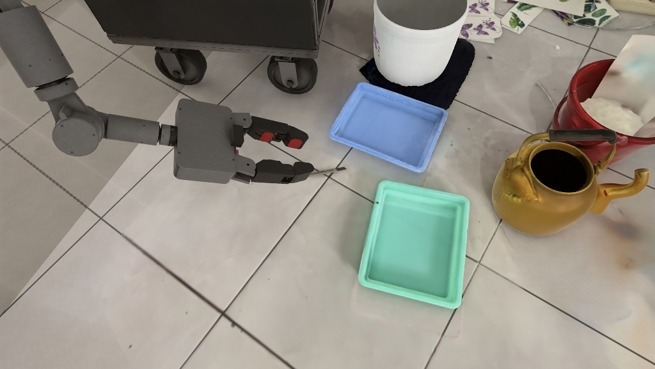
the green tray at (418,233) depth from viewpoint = 36 inches
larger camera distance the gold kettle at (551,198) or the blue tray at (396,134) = the blue tray
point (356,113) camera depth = 43 inches
